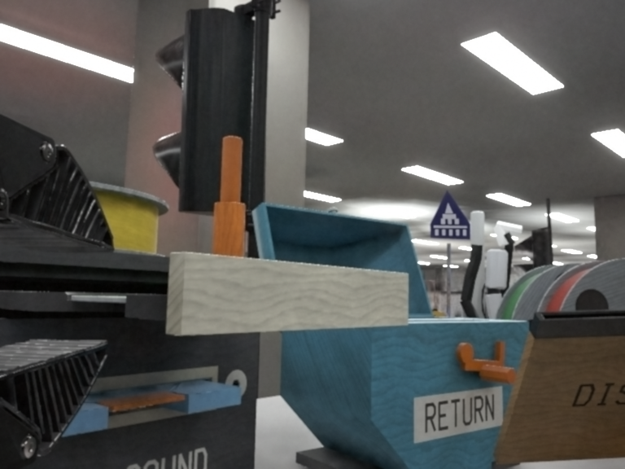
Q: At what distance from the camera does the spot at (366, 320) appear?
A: 24.9 cm.
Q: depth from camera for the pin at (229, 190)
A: 40.3 cm.
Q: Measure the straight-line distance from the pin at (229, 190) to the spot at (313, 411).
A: 18.6 cm.
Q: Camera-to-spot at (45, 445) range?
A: 15.1 cm.
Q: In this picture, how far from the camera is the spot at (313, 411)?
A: 43.6 cm.
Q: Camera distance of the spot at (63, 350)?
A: 16.6 cm.
